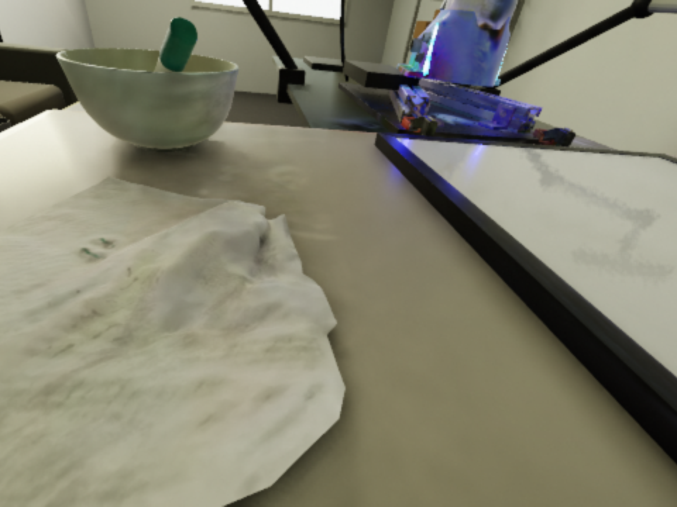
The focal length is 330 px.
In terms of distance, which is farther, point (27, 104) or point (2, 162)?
point (27, 104)

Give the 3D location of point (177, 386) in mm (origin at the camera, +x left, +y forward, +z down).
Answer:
(59, 115, 48)

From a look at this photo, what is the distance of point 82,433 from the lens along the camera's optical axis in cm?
9.9

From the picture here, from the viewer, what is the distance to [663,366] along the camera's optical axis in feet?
0.52

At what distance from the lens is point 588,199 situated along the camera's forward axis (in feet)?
1.07

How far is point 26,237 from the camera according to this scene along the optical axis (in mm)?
171

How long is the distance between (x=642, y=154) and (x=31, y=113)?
7.145 feet

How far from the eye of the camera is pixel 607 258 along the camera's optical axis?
0.23 meters

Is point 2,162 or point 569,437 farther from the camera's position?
point 2,162

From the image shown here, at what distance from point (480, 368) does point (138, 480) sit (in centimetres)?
13.9

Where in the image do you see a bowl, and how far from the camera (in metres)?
[144, 109], 0.248 metres

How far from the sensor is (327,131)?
44.8cm

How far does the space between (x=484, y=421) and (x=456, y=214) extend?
162 mm

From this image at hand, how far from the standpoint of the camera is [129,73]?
0.23 meters

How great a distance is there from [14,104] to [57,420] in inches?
78.44

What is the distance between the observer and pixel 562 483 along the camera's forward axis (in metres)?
0.12

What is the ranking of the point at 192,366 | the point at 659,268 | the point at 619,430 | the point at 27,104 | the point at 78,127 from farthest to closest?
1. the point at 27,104
2. the point at 78,127
3. the point at 659,268
4. the point at 619,430
5. the point at 192,366

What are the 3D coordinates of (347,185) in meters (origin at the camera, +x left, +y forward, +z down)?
(-0.005, 0.308, -0.062)
